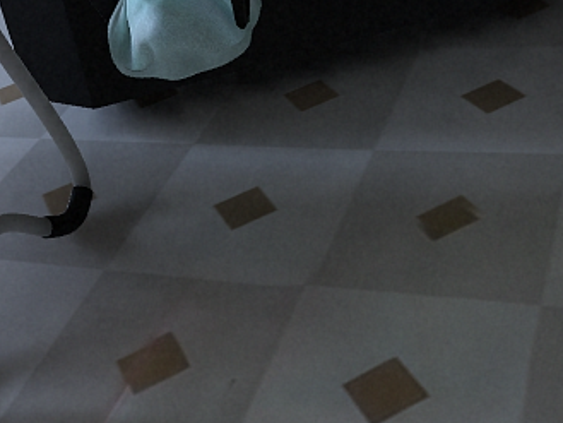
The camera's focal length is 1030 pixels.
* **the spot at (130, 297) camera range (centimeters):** 79.0
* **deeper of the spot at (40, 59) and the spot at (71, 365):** spot at (40, 59)
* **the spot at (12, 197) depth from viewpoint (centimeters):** 94.1
